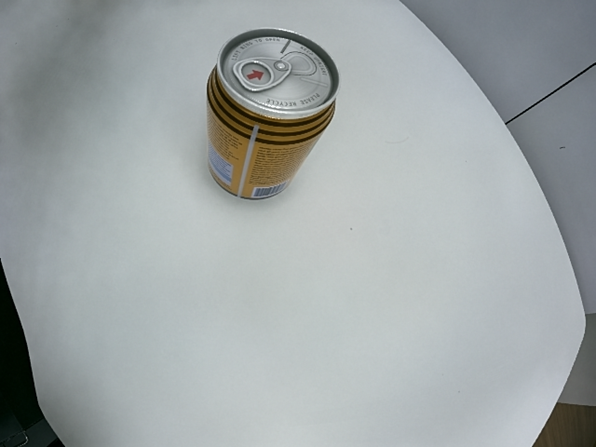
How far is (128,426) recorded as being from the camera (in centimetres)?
12.9

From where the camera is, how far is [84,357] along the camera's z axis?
13.3 cm

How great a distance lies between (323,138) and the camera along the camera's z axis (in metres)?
0.223

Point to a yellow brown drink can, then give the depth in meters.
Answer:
(266,84), 0.107 meters

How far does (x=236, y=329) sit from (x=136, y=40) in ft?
0.877

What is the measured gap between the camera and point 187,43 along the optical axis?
0.702 feet

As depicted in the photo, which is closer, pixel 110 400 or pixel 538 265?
pixel 110 400

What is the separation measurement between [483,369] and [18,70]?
55.4 cm

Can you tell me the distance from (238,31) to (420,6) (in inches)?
12.65

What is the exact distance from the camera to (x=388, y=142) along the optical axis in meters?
0.241

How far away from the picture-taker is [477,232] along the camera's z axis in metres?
0.248

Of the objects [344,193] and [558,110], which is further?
[558,110]

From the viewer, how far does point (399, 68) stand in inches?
11.05

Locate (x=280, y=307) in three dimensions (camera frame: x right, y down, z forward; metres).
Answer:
(-0.011, 0.055, 0.179)

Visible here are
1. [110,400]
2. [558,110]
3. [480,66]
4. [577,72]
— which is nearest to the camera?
[110,400]

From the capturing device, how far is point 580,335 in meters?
0.284

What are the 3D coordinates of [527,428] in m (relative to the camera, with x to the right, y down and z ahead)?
(0.293, 0.262, 0.210)

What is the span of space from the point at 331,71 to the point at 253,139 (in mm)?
51
